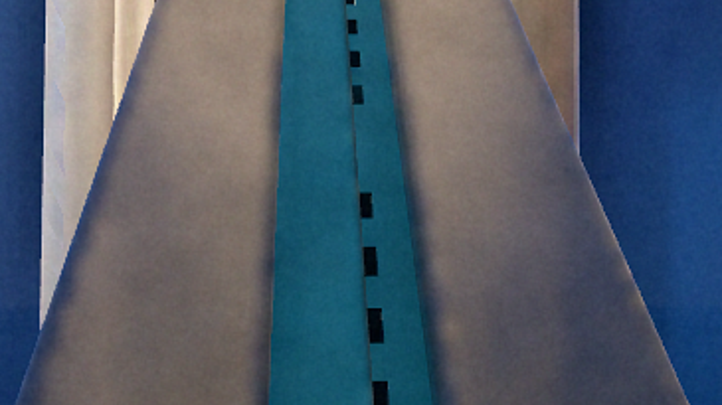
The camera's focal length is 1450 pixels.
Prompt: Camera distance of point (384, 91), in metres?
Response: Around 0.062 m.

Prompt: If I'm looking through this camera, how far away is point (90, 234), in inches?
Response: The camera is 1.9 in from point (90, 234).

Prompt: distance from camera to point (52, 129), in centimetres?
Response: About 9.8 cm.

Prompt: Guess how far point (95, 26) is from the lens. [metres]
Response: It's about 0.096 m away.

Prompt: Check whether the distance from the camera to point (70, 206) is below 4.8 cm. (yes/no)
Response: No

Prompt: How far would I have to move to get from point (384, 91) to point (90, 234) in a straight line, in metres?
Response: Roughly 0.018 m.

